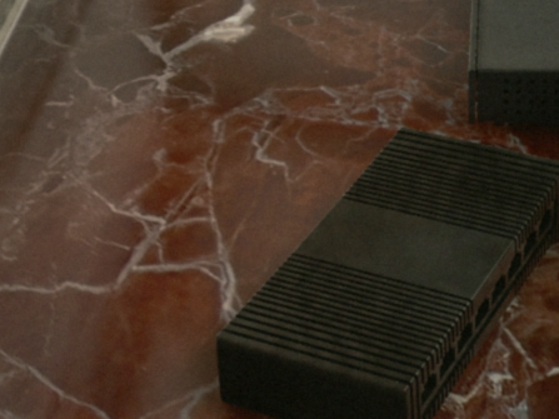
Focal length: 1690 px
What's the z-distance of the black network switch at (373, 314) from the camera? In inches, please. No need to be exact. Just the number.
21
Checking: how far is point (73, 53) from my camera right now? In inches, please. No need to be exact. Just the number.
30
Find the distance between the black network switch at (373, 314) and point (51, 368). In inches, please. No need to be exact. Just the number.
4
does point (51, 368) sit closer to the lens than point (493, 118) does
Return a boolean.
True
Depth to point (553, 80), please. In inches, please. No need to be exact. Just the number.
26
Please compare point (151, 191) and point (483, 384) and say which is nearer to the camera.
point (483, 384)
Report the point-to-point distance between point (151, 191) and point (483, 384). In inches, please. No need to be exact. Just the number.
7
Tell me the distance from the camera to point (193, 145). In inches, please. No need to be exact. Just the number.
27
